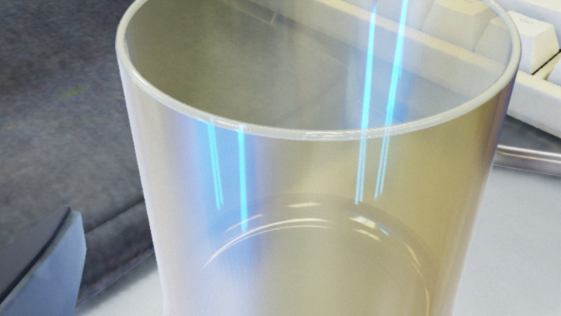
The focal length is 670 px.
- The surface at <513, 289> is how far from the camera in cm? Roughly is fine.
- Close to 19 cm.
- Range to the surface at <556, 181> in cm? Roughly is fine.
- Depth: 23 cm.
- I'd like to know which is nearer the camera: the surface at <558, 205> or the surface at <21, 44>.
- The surface at <558, 205>, it seems.
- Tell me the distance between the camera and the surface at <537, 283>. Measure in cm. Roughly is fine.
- Close to 19 cm.
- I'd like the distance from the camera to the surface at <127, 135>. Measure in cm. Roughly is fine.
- Maybe 21 cm.
